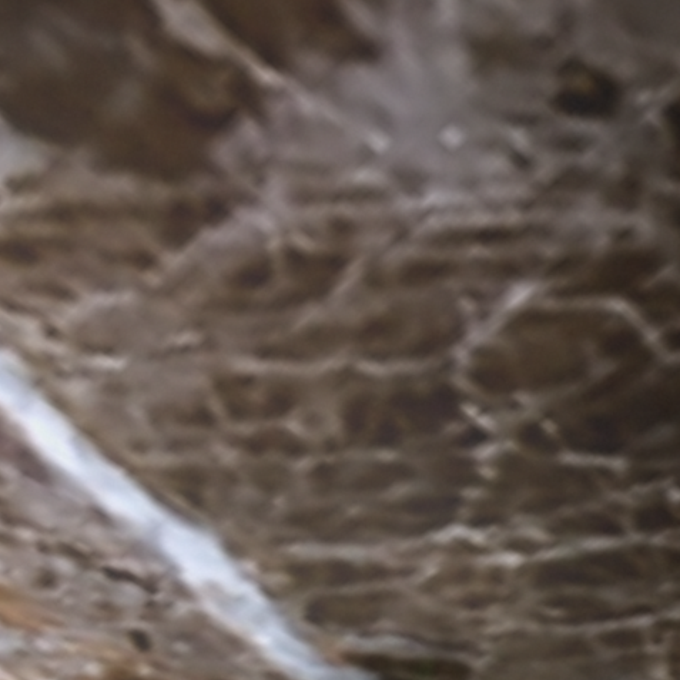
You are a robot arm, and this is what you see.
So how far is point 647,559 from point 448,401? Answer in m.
0.022 m
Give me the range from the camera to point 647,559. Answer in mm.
94 mm
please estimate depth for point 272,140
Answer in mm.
72 mm
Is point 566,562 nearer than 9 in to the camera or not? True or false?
True
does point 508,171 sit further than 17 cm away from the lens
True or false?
False
